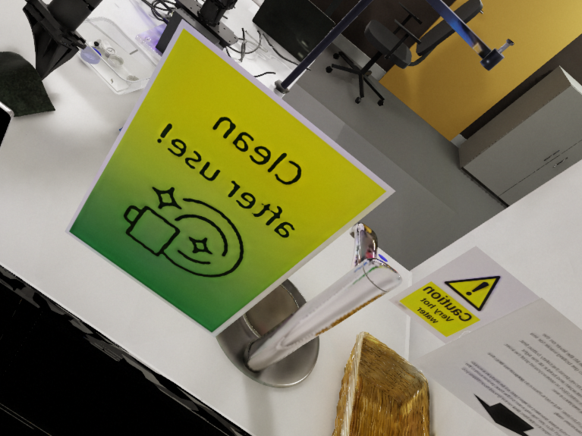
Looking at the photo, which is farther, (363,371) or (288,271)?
(363,371)

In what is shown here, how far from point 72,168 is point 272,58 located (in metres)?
1.184

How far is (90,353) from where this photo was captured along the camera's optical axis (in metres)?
0.652

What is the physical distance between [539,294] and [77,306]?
0.712 metres

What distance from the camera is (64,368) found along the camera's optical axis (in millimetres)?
697

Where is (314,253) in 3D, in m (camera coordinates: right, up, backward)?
(0.021, -0.033, -0.439)

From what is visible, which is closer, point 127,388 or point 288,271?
point 288,271

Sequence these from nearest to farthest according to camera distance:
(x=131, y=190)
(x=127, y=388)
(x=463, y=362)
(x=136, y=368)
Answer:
(x=131, y=190) → (x=463, y=362) → (x=136, y=368) → (x=127, y=388)

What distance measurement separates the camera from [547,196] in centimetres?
93.7

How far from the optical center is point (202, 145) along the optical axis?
39.6cm

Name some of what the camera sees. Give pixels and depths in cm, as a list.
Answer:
- brown wicker basket [398, 412]: 86.3 cm

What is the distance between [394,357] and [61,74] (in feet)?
2.626

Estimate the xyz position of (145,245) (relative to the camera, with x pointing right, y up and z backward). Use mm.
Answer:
(-155, -29, -489)

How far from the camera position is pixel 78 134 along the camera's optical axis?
0.779 m

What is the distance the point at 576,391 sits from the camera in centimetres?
46.4

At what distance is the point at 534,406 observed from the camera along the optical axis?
1.605 ft

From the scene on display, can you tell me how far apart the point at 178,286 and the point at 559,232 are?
0.678m

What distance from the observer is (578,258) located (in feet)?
2.563
